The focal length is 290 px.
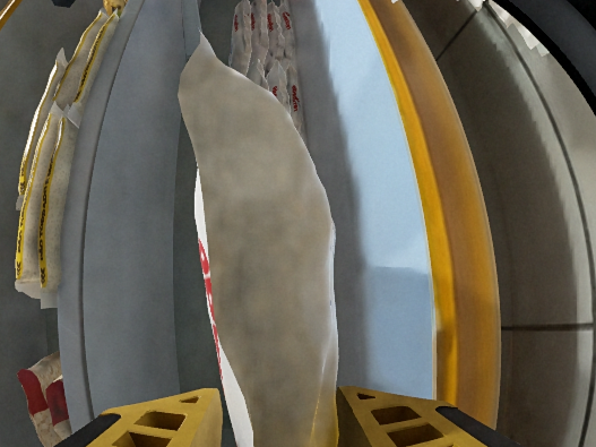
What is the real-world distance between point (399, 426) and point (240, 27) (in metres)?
0.619

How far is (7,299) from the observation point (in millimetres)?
344

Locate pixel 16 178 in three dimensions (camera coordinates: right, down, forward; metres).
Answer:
(-0.573, -0.105, 0.391)

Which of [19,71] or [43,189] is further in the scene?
[19,71]

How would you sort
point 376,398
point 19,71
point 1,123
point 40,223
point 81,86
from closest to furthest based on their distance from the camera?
point 376,398 < point 40,223 < point 81,86 < point 1,123 < point 19,71

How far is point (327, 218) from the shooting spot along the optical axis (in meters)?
0.074

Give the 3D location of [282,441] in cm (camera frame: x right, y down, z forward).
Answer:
(-0.2, 4.1, 4.4)

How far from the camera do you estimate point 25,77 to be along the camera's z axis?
367mm

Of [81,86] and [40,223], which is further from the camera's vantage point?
[81,86]

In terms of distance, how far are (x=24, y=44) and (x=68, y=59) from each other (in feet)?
0.711

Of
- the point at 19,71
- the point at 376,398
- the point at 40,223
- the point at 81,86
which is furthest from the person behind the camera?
the point at 19,71

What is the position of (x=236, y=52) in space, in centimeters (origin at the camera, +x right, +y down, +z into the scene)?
(-10.9, -32.4, 47.6)

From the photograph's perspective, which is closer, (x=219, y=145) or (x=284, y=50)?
(x=219, y=145)

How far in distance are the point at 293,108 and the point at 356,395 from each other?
45.9cm

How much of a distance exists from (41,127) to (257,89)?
0.275 m

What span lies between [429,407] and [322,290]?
41 millimetres

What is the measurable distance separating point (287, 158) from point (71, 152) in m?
0.251

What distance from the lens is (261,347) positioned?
0.152ft

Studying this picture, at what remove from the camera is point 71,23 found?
1.613 feet

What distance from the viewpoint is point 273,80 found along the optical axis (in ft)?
1.512

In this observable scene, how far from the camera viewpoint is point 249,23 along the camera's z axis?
490 mm

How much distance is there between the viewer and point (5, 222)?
0.357 meters

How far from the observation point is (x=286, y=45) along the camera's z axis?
486 mm
